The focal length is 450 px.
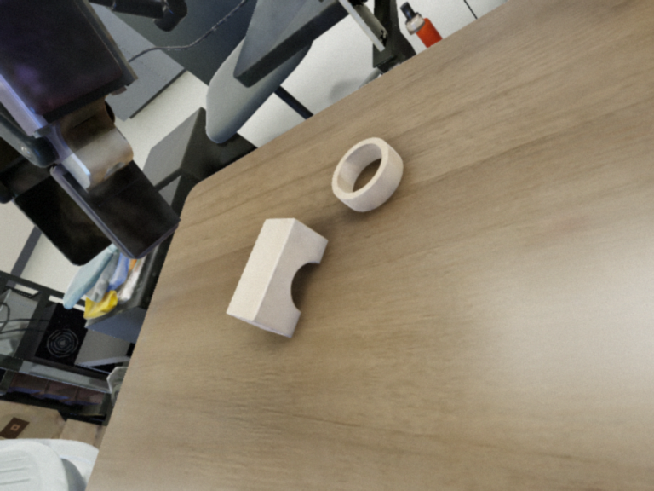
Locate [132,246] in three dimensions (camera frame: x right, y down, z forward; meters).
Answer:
(-0.064, 0.000, 0.147)

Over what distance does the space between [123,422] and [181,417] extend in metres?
0.082

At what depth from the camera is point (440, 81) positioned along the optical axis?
26.3cm

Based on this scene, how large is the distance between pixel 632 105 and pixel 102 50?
18.7 centimetres

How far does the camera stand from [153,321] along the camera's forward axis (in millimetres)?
386

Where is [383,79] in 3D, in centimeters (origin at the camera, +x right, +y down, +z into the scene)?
(3.9, -11.3, 30.6)

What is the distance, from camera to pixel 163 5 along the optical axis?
0.610m

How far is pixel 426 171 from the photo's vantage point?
0.781ft

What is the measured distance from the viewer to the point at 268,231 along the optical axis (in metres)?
0.263

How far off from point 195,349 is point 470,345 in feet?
0.684

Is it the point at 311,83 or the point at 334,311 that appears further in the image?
the point at 311,83

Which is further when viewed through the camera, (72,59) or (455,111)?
(455,111)

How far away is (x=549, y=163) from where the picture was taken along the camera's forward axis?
18.9 centimetres

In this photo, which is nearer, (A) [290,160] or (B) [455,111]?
(B) [455,111]

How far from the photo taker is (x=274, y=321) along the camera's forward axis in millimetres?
243

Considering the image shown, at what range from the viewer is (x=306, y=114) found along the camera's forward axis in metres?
1.334

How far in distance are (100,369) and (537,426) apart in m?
1.901
